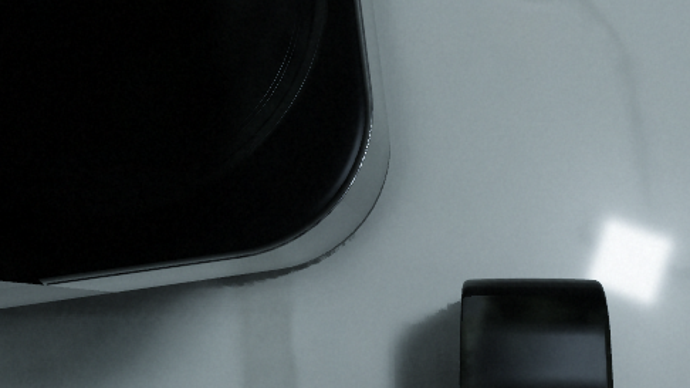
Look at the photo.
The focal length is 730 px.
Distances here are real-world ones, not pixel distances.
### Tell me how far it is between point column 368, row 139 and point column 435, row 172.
4.7 centimeters

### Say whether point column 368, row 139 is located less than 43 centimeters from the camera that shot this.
Yes

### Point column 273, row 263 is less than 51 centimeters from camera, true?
Yes

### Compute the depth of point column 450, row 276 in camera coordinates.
22.4 centimeters

